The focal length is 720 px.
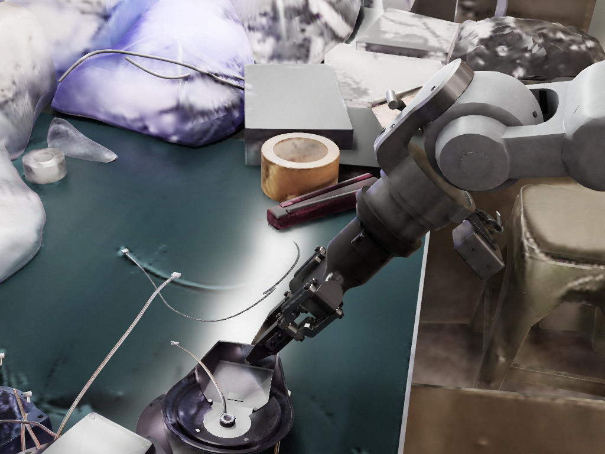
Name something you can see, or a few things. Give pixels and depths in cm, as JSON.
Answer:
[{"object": "tape roll", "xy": [315, 162], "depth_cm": 98.1}, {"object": "loose grey wire", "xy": [273, 288], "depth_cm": 83.8}, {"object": "purple housing", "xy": [253, 422], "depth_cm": 63.4}]

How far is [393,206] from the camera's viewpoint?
58.8 cm

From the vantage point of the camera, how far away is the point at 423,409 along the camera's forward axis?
899mm

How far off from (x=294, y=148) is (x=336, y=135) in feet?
0.22

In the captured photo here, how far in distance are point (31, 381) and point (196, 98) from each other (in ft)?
1.84

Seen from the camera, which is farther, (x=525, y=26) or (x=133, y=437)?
(x=525, y=26)

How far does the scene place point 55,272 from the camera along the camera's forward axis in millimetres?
854

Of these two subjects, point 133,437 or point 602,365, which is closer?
point 133,437

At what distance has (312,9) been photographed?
4.715 ft

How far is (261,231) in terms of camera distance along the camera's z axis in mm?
942

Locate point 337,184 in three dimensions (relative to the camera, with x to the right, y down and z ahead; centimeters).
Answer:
(4.9, -6.0, 100.2)

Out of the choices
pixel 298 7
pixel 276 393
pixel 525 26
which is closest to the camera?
pixel 276 393

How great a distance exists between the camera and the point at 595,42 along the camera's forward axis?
174.5cm

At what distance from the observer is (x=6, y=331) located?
76.5 cm

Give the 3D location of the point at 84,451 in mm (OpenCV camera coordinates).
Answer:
(-161, 166, 527)

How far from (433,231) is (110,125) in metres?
0.89

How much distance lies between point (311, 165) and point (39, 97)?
0.52m

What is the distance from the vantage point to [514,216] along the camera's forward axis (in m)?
1.60
